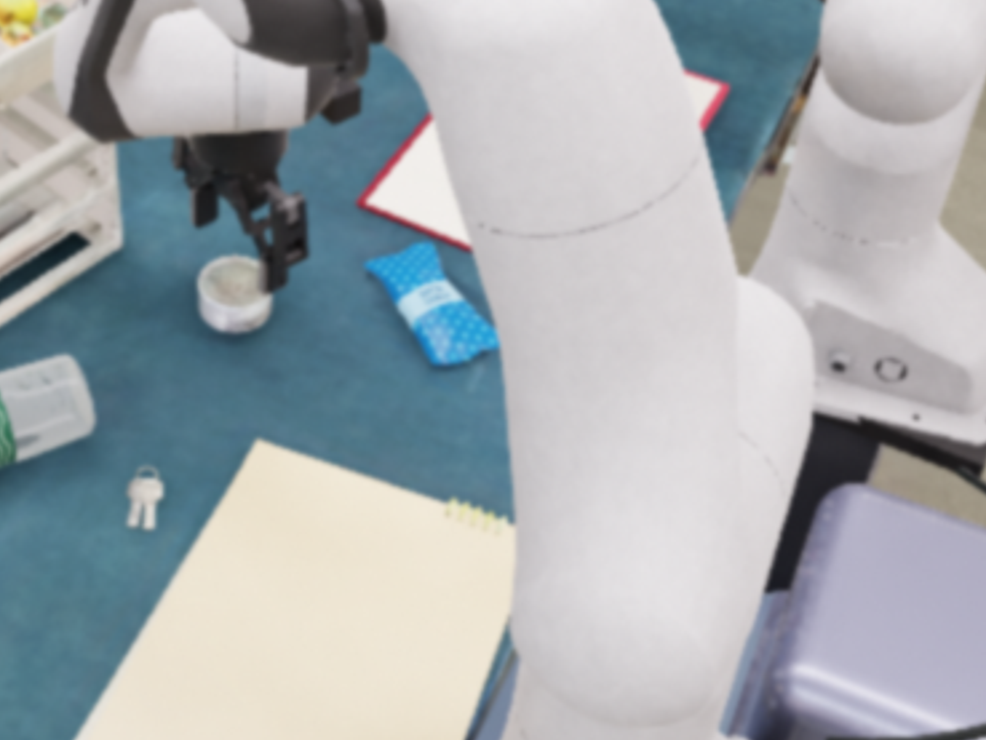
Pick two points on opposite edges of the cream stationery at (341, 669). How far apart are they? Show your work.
Physical span ~ 22.1 cm
Opposite edges: (163, 593), (470, 724)
Span in pixels = sqrt((470 - 163)**2 + (724 - 593)**2) = 334 px
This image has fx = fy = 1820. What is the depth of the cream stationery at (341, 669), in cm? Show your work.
Distance = focal length * physical span / span in pixels = 1820 * 22.1 / 334 = 120.4 cm
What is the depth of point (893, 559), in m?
1.238
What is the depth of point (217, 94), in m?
1.144
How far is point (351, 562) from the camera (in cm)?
126.0
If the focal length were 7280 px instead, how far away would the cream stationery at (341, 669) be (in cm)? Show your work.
Distance = focal length * physical span / span in pixels = 7280 * 22.1 / 334 = 481.7 cm
